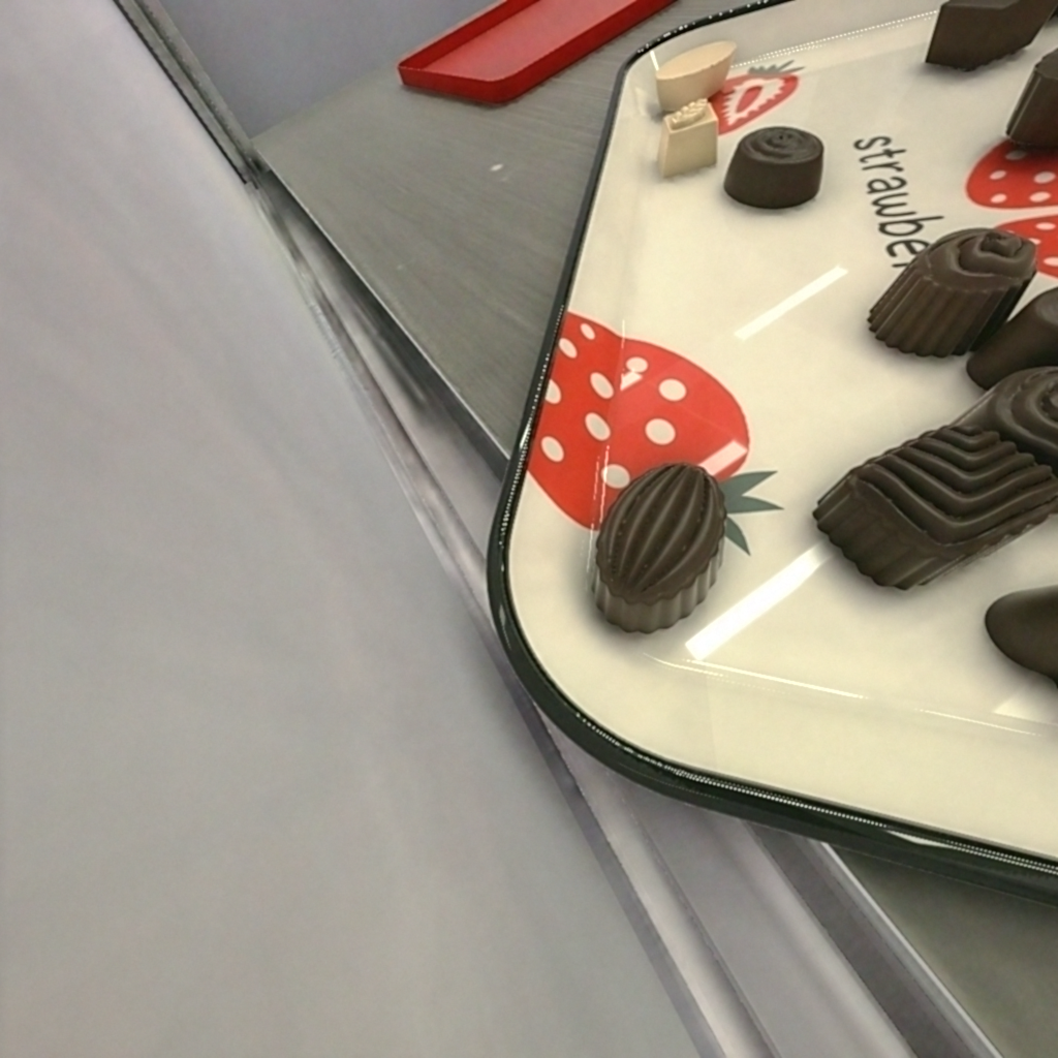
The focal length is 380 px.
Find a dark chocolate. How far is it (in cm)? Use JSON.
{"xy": [959, 487], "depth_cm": 6.5}
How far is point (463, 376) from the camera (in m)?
0.144
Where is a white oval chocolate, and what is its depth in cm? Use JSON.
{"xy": [682, 91], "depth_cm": 18.3}
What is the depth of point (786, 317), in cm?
11.4
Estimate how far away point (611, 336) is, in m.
0.125
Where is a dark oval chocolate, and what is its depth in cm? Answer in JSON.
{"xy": [671, 553], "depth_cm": 7.0}
